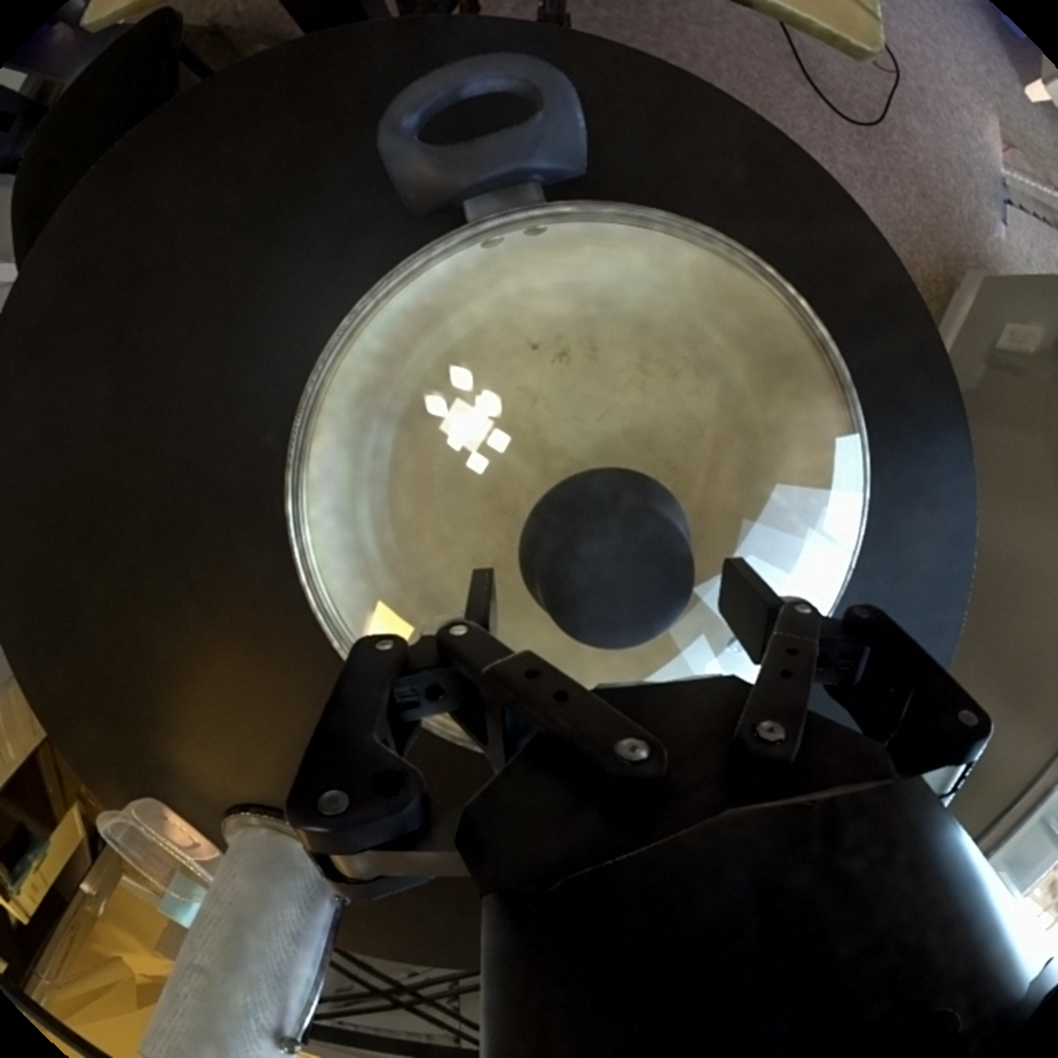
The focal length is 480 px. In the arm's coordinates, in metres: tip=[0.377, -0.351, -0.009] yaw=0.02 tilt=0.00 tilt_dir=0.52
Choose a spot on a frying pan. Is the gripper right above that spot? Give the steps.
Frying pan: at (557, 131)
Going straight down, the gripper lands at: (603, 566)
Offset right in the picture ~ -0.012 m
Offset up in the picture ~ 0.169 m
Picture right, in the arm's axes = (cos(yaw), sin(yaw)) = (cos(0.02), sin(0.02)) = (1.000, 0.020)
Picture up, in the arm's axes = (-sin(yaw), cos(yaw)) = (-0.020, 1.000)
Move = offset right * picture right + offset up * picture up = -0.012 * (1.000, 0.020) + 0.169 * (-0.020, 1.000) = (-0.015, 0.169) m
New position = tip + move = (0.377, -0.351) + (-0.015, 0.169) = (0.362, -0.182) m
Distance to move = sqrt((-0.015)**2 + 0.169**2) = 0.170 m
Lined up (within 0.02 m)? 0.170 >= 0.02, so no
